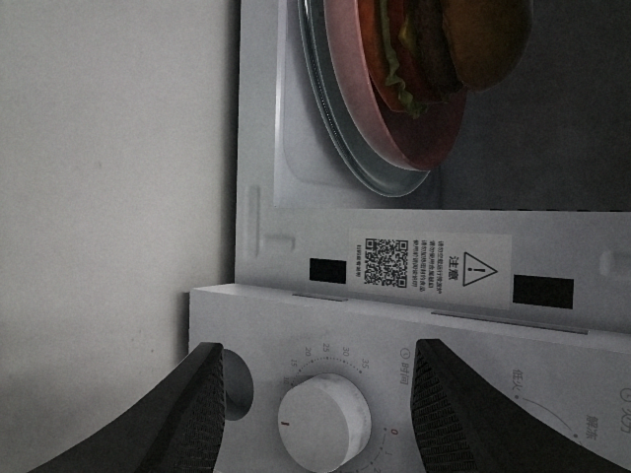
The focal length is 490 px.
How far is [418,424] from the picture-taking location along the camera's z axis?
118 millimetres

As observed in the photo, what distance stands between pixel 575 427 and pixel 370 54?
24.1cm

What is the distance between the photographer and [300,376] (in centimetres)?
22.9

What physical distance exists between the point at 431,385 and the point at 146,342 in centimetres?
19.9

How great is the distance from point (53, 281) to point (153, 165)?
0.259 feet

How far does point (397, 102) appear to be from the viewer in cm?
34.6

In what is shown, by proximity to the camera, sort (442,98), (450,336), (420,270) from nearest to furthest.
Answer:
(450,336) → (420,270) → (442,98)

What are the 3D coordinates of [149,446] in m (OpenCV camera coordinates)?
(-0.026, 0.032, 0.076)

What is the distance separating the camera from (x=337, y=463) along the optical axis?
19.7 centimetres

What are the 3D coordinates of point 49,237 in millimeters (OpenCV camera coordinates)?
(-119, 1, 221)

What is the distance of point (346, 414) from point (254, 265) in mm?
116

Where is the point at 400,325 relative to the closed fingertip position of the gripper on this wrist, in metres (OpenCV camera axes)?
(0.033, 0.002, 0.076)

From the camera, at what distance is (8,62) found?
20.4cm

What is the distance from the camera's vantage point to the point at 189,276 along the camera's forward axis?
0.291 meters

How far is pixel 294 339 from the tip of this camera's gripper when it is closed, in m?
0.108

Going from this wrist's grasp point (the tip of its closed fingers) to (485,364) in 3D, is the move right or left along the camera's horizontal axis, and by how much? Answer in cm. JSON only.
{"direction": "right", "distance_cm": 6.1}

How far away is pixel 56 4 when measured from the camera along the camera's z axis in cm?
22.0

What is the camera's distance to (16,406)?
8.36 inches

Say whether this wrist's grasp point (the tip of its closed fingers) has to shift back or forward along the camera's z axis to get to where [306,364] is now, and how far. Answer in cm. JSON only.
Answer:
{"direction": "forward", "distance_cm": 10.3}

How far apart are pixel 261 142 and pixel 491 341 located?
168mm

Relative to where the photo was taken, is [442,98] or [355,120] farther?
[442,98]

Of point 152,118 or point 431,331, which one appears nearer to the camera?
point 431,331

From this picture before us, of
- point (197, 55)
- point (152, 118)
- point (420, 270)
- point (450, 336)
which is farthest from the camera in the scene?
point (197, 55)

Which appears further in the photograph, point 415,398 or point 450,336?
point 450,336

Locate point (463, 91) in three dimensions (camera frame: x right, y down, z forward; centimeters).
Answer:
(13.0, -12.7, 43.1)

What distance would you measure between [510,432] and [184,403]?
56 millimetres

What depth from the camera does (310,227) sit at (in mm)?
266
